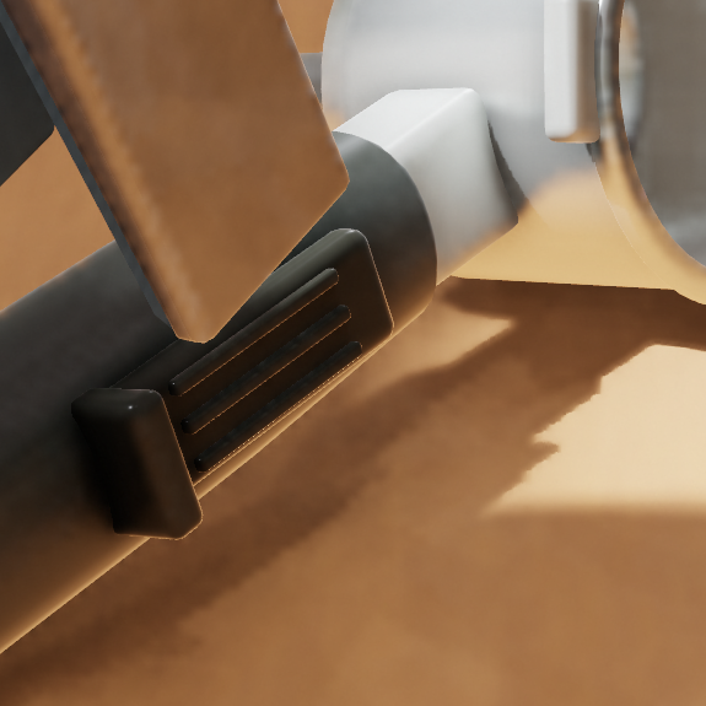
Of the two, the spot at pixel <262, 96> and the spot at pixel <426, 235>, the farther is the spot at pixel <426, 235>.
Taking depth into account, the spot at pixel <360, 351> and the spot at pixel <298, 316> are 1 cm apart.
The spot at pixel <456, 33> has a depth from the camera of 39 cm.
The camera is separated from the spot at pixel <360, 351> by 35 cm.
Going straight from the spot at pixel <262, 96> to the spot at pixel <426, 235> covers 10 cm.
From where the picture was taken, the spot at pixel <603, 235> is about 38 cm away.
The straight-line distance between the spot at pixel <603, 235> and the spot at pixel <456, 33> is 3 cm.
